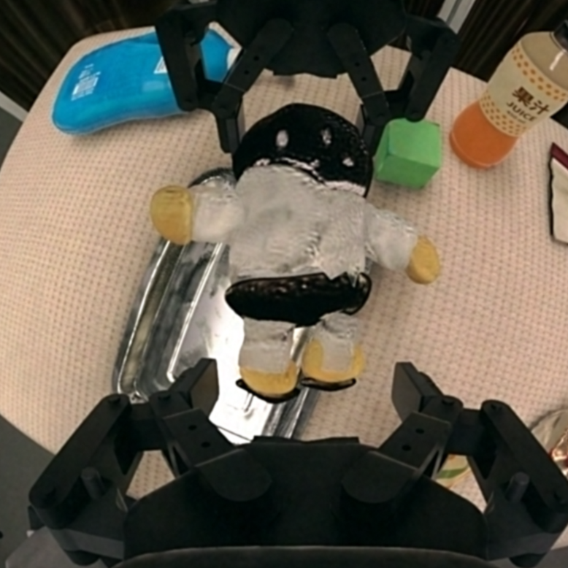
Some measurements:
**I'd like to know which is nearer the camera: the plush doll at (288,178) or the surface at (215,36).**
the plush doll at (288,178)

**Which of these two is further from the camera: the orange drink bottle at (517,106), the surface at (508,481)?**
the orange drink bottle at (517,106)

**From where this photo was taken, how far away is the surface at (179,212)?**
15.3 cm

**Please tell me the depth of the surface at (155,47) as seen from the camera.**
25.9 cm

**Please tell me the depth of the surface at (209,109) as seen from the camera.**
15.4 cm

